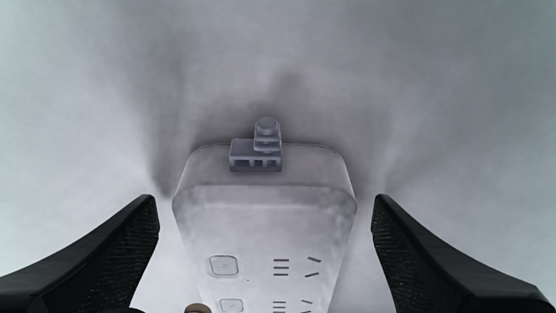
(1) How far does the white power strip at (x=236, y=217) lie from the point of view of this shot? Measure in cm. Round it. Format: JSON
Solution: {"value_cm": 12}
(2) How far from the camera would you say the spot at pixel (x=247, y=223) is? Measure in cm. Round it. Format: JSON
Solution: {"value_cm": 12}
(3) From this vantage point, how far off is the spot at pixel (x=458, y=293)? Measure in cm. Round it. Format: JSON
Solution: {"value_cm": 8}
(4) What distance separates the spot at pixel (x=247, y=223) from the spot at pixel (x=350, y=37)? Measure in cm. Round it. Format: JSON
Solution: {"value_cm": 7}
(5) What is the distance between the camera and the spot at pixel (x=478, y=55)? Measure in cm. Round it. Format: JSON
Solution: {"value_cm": 11}
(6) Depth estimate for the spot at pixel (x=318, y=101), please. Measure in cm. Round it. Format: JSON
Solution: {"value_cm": 12}
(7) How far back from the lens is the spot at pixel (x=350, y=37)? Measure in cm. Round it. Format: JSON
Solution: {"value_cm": 10}
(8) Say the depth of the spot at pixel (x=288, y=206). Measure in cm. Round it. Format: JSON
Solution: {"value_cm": 11}
